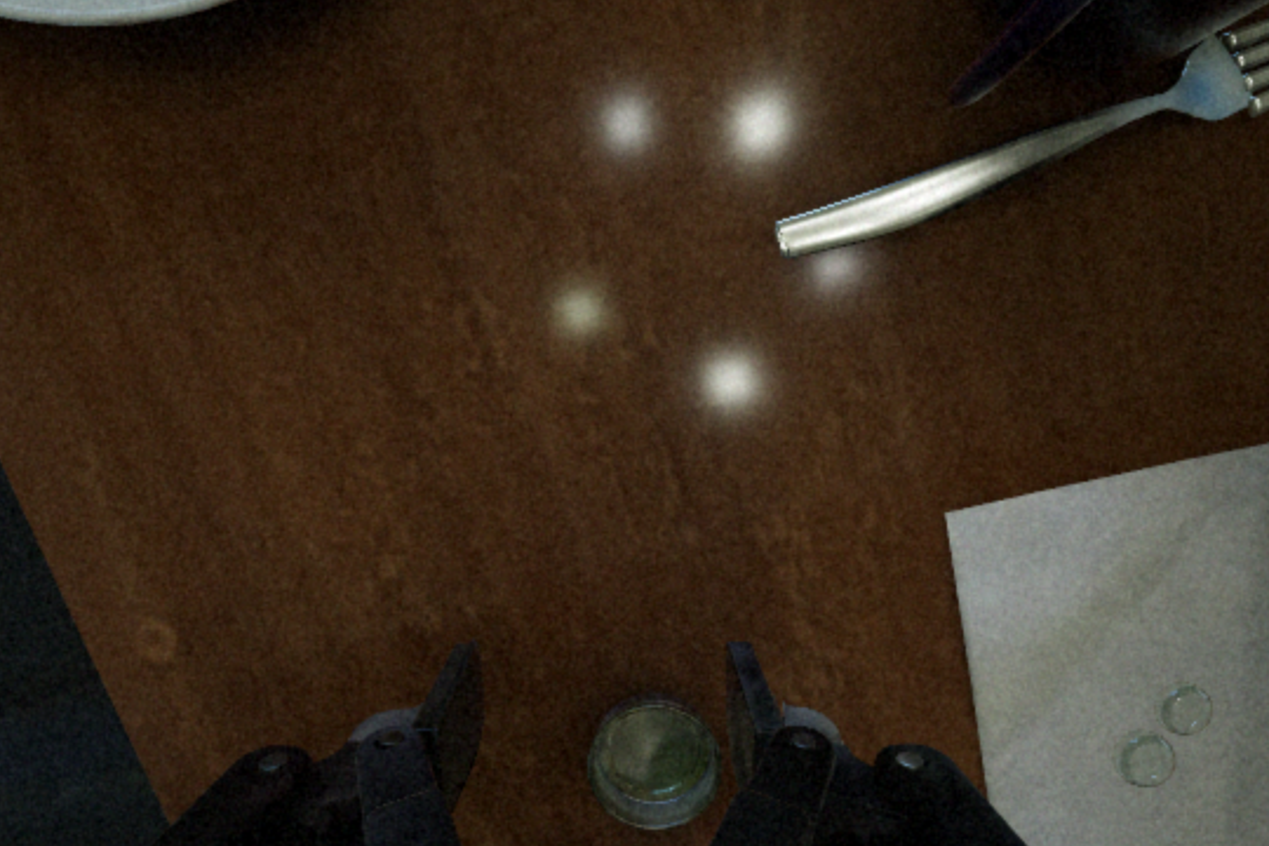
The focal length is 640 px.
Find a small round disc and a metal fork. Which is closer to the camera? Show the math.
Small round disc: at (645, 764), depth ≈ 21.6 cm
Metal fork: at (983, 172), depth ≈ 18.6 cm
Comparison: 18.6 < 21.6
Answer: metal fork
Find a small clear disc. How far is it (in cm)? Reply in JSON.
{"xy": [1178, 699], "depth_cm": 20.7}
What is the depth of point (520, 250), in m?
0.198
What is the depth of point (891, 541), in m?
0.210
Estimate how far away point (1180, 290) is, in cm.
20.0
